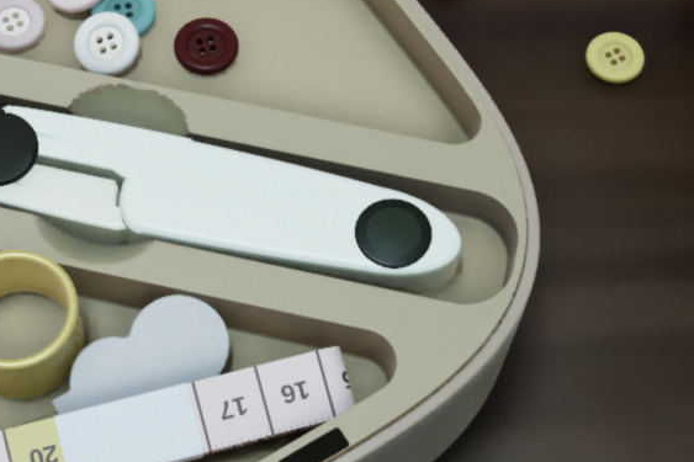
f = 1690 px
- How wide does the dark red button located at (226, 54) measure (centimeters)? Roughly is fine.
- 1 centimeter
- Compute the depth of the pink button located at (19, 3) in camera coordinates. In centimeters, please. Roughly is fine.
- 29 centimeters
